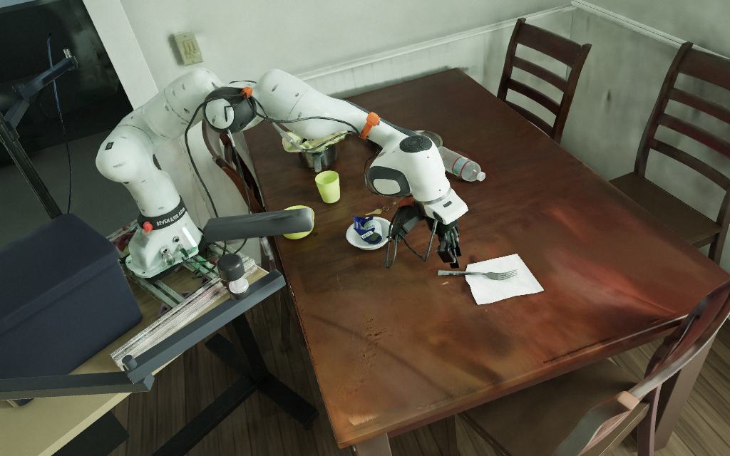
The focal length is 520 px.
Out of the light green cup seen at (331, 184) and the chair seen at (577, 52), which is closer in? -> the light green cup
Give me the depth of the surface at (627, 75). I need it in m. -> approximately 2.18 meters
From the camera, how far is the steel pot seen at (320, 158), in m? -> approximately 1.77 meters
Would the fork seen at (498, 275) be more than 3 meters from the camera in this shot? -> no
